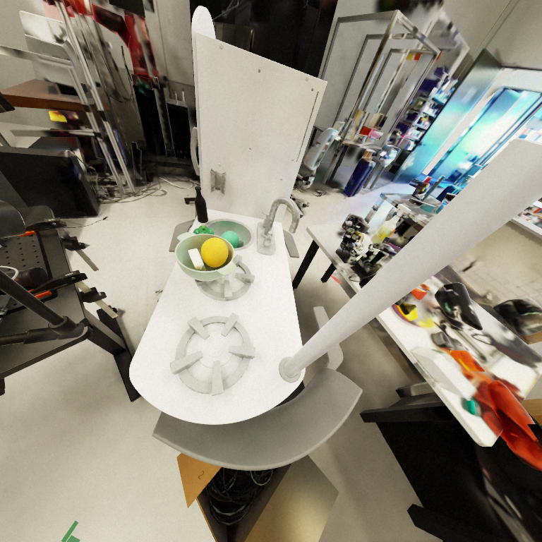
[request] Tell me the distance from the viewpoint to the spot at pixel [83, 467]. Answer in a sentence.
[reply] Looking through the camera, the spot at pixel [83, 467] is about 72.9 cm away.
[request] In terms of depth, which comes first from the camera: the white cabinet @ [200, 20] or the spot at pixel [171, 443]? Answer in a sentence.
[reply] Of the white cabinet @ [200, 20] and the spot at pixel [171, 443], the camera is closer to the spot at pixel [171, 443].
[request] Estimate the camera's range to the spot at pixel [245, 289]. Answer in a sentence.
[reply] From where the picture was taken, the spot at pixel [245, 289] is about 41.2 cm away.
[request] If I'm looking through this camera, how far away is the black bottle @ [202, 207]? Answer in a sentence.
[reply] The depth of the black bottle @ [202, 207] is 51.6 cm.
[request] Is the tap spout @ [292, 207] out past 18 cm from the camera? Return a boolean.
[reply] True
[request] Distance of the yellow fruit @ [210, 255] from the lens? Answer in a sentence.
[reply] Relative to the camera, the yellow fruit @ [210, 255] sits at a depth of 36.6 cm.
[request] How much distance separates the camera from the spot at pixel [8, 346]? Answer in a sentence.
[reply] The camera's distance to the spot at pixel [8, 346] comes out to 36.5 cm.
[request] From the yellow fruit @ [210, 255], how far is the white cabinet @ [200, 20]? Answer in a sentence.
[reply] The Euclidean distance from the yellow fruit @ [210, 255] to the white cabinet @ [200, 20] measures 48.7 cm.
